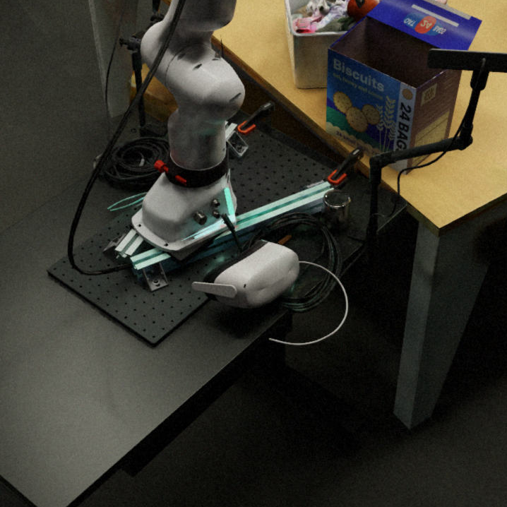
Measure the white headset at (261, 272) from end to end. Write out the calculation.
Physical size: about 17.9 cm
Edges: (216, 301), (294, 252)
Size in the image = sqrt((294 - 216)^2 + (301 - 252)^2) = 92 px
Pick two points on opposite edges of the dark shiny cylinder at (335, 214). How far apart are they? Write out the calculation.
Physical size: about 9.2 cm
Edges: (335, 189), (335, 233)
Size in the image = 233 - 189 = 44 px
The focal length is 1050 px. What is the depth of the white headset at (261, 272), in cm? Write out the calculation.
Depth = focal length * physical size / size in the image = 1050 * 17.9 / 92 = 204.3 cm
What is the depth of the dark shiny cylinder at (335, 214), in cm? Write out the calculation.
Depth = focal length * physical size / size in the image = 1050 * 9.2 / 44 = 219.5 cm
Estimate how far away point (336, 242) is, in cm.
216.6
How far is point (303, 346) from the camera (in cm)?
296.5
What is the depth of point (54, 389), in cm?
193.0
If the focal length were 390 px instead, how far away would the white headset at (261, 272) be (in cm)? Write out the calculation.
Depth = focal length * physical size / size in the image = 390 * 17.9 / 92 = 75.9 cm
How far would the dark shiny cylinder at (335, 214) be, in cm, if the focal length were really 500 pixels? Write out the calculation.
Depth = focal length * physical size / size in the image = 500 * 9.2 / 44 = 104.5 cm
